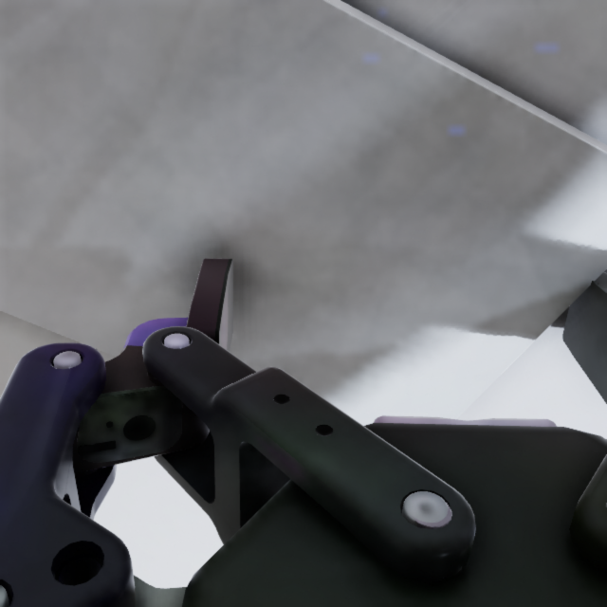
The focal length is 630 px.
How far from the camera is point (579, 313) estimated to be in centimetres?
15.8

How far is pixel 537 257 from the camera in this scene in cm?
14.9

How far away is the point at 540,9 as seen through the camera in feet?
0.399

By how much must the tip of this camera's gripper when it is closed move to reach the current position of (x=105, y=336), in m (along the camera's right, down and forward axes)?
(-0.082, 0.017, 0.009)

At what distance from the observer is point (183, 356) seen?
11.0 centimetres

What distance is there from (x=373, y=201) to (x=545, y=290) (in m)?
0.049

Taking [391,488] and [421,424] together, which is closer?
[391,488]

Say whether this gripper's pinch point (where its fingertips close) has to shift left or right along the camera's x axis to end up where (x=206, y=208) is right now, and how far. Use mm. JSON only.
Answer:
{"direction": "left", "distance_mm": 49}

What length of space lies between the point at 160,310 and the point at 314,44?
0.083m

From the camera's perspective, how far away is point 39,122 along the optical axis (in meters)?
0.142

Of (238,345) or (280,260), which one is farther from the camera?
(238,345)

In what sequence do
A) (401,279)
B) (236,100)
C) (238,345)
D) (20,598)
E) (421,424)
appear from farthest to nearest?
1. (238,345)
2. (401,279)
3. (236,100)
4. (421,424)
5. (20,598)

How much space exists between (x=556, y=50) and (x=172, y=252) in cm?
9.8

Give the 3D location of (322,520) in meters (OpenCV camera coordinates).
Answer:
(0.003, 0.028, 0.082)

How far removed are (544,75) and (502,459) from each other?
0.081 metres

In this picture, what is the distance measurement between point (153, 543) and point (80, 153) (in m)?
0.206

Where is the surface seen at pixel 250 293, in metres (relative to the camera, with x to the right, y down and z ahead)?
(-0.014, -0.003, 0.166)

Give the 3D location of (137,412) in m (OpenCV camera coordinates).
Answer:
(-0.029, 0.019, 0.112)

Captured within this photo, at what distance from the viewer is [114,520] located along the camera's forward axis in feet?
0.923

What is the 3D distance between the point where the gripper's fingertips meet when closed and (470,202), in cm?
3.7

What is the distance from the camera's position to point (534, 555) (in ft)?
0.256

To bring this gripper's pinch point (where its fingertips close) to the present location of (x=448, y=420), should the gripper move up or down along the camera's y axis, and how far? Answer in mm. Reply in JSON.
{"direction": "down", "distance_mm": 26}

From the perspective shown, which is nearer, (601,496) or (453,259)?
(601,496)

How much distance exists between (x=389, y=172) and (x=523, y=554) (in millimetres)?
87

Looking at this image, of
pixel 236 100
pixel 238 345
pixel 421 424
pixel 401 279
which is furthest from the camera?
pixel 238 345

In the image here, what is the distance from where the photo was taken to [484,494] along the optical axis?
0.285 ft

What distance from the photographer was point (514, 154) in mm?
134
